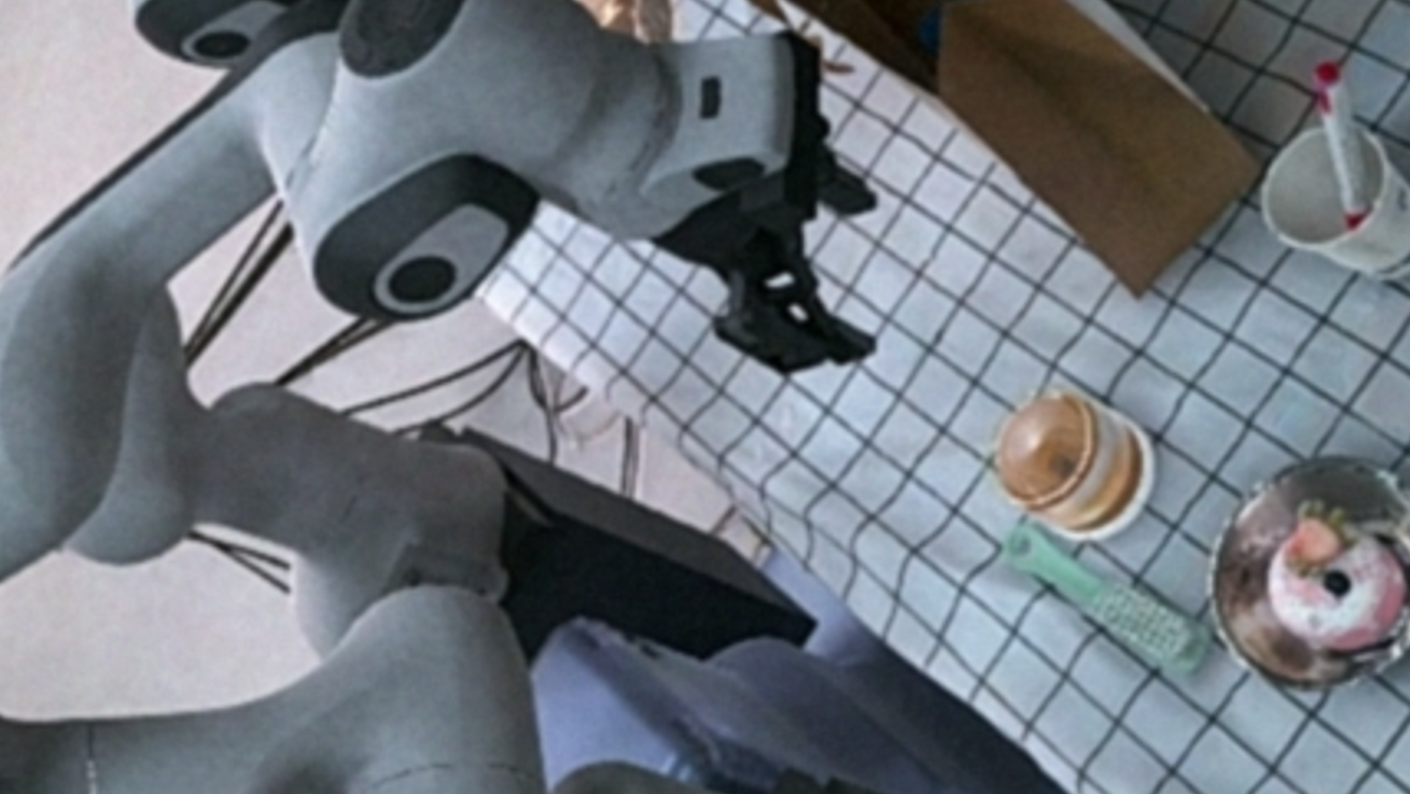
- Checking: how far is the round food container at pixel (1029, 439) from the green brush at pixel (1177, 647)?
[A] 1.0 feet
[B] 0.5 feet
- B
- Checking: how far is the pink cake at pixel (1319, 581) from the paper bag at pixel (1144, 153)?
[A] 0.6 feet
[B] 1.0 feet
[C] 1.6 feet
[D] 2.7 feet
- B
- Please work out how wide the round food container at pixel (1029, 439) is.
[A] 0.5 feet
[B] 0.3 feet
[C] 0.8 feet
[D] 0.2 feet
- B
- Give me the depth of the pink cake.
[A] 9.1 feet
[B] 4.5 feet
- B
